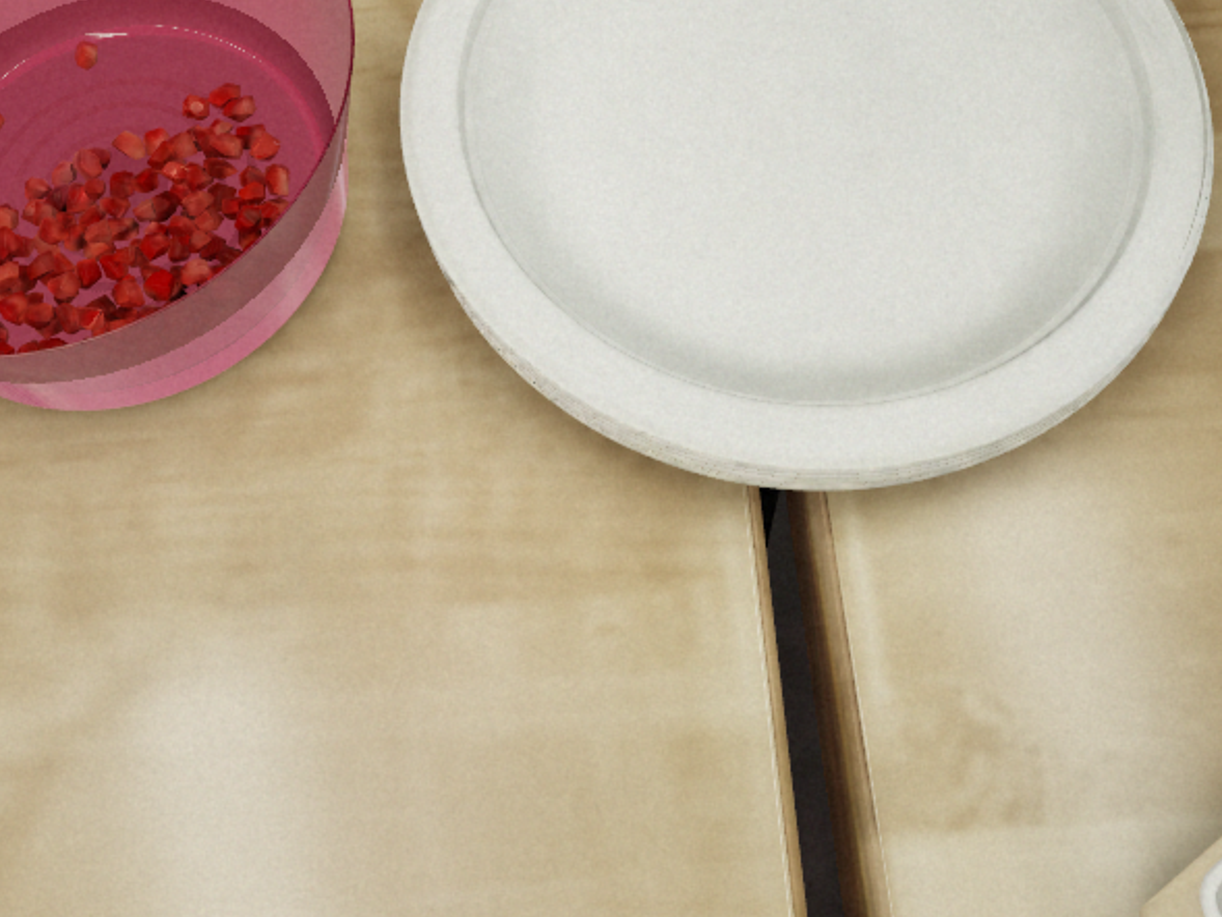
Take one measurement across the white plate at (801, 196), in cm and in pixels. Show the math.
True size ≈ 15.2 cm
Opposite edges: (402, 143), (1213, 143)
Size in pixels = 1213 - 402 = 811 px
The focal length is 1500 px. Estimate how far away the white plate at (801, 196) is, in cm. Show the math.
Distance = focal length * true size / size in pixels = 1500 * 15.2 / 811 = 28.1 cm
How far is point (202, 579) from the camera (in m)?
0.280
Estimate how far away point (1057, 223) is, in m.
0.287
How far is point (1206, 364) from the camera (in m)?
0.287
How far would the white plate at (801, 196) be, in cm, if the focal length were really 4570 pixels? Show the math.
Distance = focal length * true size / size in pixels = 4570 * 15.2 / 811 = 85.7 cm
